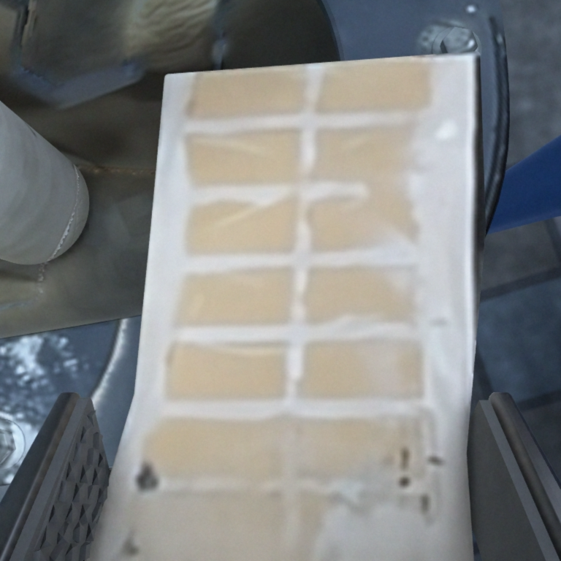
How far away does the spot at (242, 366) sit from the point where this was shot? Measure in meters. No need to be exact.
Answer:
0.11 meters from the camera.
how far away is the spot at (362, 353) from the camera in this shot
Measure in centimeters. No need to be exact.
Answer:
11 centimeters, roughly.
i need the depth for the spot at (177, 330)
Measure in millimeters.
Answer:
Close to 116 millimeters.
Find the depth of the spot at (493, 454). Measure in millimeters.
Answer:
About 98 millimeters.
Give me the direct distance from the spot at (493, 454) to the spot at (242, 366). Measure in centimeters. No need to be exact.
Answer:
About 5 centimeters, straight-line.
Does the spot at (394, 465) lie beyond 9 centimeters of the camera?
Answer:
yep
